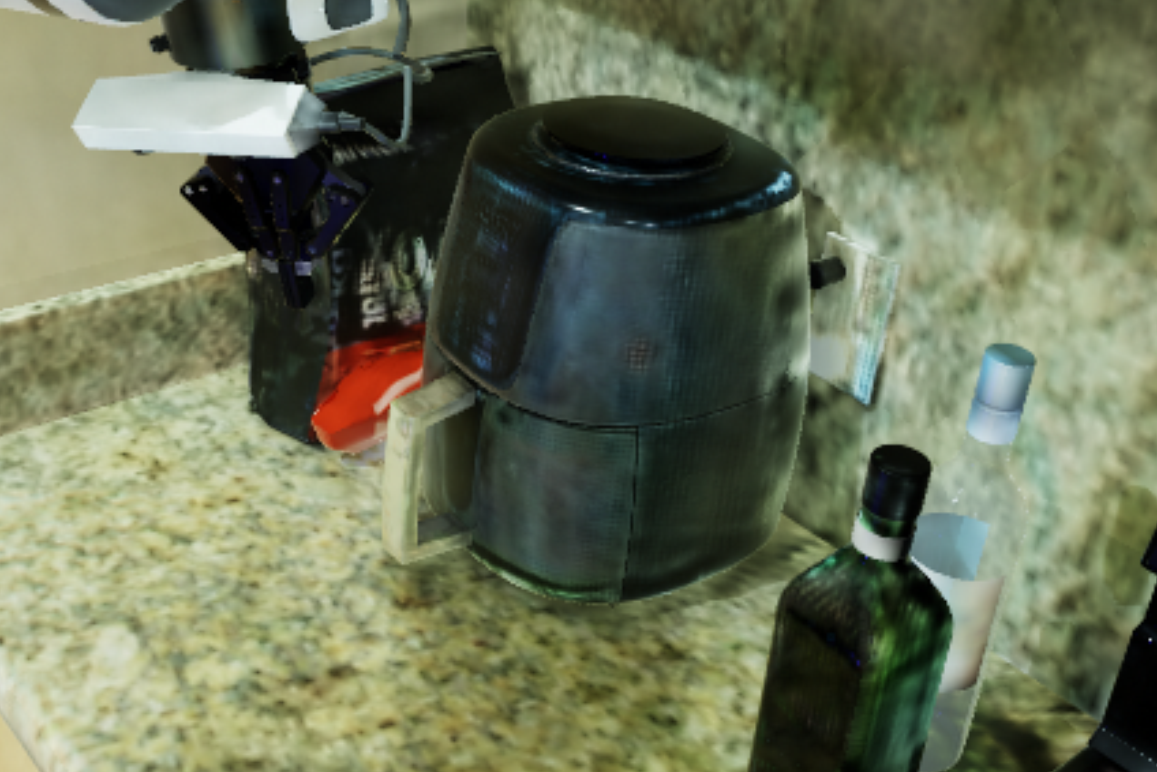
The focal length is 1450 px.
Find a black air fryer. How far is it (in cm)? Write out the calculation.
Location: (661, 274)
Edges: (553, 599), (669, 104)
Size in the image = √((669 − 553)² + (599 − 104)²) = 508 px
Physical size ≈ 37.5 cm
Depth = focal length × physical size ÷ size in the image = 1450 × 37.5 ÷ 508 = 107.0 cm
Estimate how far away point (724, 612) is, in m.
1.119
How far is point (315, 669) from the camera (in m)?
1.026
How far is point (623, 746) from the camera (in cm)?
98.5
